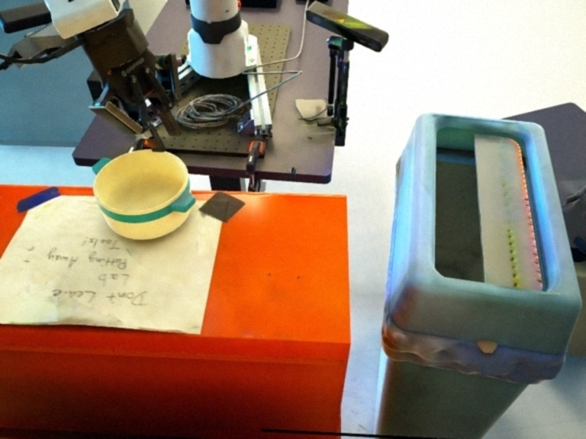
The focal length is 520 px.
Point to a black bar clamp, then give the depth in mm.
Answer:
(251, 163), 1099 mm

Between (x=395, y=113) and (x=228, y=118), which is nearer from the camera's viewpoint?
(x=228, y=118)

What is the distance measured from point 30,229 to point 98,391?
248 mm

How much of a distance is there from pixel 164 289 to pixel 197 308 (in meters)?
0.053

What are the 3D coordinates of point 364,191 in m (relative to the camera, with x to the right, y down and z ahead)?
(0.298, -0.116, 2.162)

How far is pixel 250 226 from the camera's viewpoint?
0.716 metres

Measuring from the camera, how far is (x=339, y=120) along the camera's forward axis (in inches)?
46.91

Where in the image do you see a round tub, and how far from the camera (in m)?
(146, 191), 0.757 m

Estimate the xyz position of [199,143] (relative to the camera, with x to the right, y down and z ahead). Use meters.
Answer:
(-0.216, -0.175, 1.194)

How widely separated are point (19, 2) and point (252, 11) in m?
0.880

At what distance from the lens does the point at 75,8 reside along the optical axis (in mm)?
528

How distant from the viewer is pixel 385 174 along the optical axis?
2.234m

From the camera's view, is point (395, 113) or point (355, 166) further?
point (395, 113)

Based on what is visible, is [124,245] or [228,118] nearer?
[124,245]

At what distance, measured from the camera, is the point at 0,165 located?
228.4 centimetres

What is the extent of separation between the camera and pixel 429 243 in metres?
0.858

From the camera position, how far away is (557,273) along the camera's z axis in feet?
2.676

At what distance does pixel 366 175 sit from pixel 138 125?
1662 mm

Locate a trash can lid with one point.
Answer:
(523, 321)

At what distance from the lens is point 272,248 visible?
0.691 m
